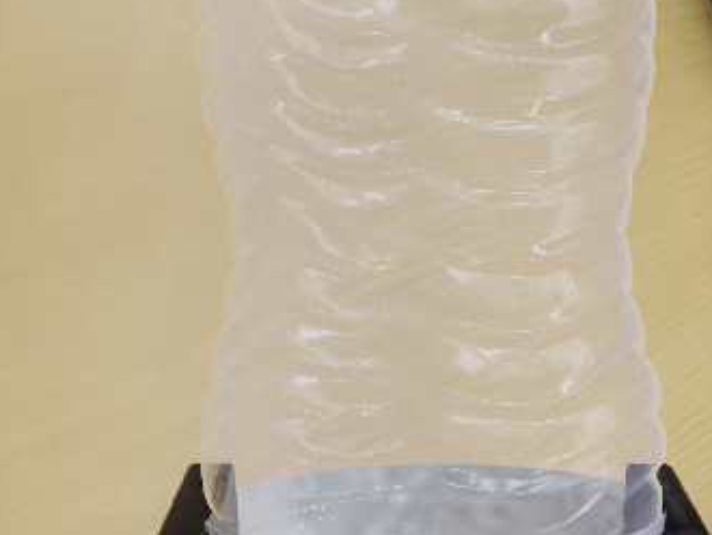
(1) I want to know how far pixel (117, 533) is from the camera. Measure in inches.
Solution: Pixel (117, 533) appears at a camera distance of 9.9 in.
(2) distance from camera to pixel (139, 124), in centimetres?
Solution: The depth of pixel (139, 124) is 25.2 cm.
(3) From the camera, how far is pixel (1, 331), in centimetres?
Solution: The range from the camera to pixel (1, 331) is 23.3 cm.
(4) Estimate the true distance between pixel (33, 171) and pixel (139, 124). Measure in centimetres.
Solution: From pixel (33, 171) to pixel (139, 124) it is 2.9 cm.
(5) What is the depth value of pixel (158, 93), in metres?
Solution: The distance between the lens and pixel (158, 93) is 0.255 m.
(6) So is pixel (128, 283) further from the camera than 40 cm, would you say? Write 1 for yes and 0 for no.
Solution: 0
